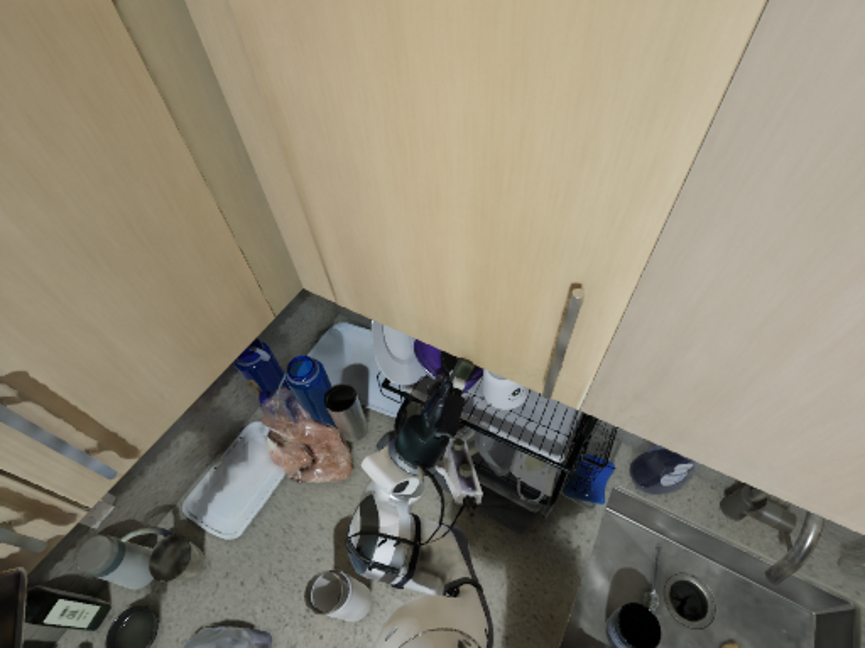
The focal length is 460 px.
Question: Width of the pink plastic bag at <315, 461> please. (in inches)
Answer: 6

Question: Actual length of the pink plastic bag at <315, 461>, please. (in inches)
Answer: 11

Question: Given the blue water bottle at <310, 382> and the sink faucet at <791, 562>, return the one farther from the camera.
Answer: blue water bottle

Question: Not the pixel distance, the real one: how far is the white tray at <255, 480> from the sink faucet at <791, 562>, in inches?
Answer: 44

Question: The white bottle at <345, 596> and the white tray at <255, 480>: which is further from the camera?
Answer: white tray

